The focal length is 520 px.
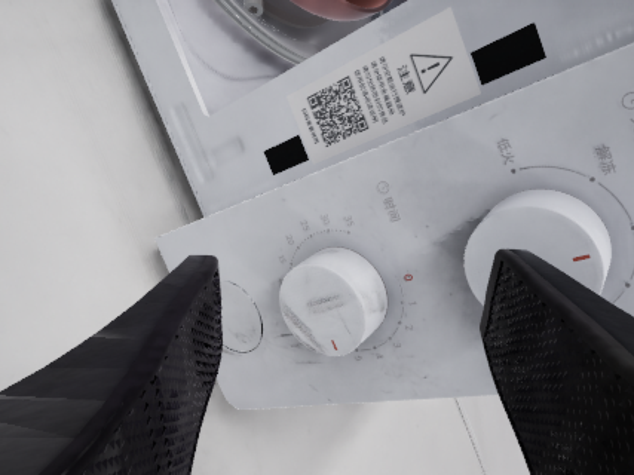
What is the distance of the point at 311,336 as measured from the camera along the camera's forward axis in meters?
0.192

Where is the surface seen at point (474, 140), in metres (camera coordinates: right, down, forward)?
(0.047, -0.029, 0.156)

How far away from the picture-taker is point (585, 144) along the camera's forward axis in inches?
5.52

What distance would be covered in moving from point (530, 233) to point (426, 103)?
78 millimetres

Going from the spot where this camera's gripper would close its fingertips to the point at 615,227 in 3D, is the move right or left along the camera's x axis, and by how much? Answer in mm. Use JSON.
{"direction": "right", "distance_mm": 75}

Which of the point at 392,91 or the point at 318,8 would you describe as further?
the point at 318,8

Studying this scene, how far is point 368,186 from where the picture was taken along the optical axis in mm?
180

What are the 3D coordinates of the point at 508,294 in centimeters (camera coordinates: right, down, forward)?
(3.6, 1.1, 9.8)

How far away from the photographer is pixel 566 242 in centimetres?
13.4

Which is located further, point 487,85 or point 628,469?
point 487,85

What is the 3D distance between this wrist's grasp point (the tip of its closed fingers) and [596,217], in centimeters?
7.8

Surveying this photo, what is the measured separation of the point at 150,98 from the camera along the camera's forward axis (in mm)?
293

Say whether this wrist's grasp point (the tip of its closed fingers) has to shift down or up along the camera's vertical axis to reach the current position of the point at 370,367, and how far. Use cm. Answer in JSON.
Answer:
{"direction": "down", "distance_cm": 4.0}

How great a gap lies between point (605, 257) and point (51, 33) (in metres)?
0.261

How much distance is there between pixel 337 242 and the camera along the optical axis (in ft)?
0.637

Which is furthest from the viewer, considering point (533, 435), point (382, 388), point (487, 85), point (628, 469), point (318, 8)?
point (318, 8)

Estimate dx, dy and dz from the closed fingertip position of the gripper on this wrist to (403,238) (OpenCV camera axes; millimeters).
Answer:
(23, -11, 69)

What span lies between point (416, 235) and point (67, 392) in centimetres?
13.3

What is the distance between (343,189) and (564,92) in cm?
7.7

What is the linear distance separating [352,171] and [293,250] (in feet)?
0.144

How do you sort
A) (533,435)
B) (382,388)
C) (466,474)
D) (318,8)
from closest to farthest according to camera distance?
(533,435) < (382,388) < (318,8) < (466,474)

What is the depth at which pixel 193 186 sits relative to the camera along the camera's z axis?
0.276 meters

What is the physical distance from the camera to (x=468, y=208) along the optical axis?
16.3 cm

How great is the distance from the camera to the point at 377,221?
182 mm

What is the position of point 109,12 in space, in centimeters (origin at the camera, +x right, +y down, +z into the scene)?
(-11.4, -12.3, 28.5)

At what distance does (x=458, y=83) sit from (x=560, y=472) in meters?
0.143

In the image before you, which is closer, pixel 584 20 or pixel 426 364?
pixel 584 20
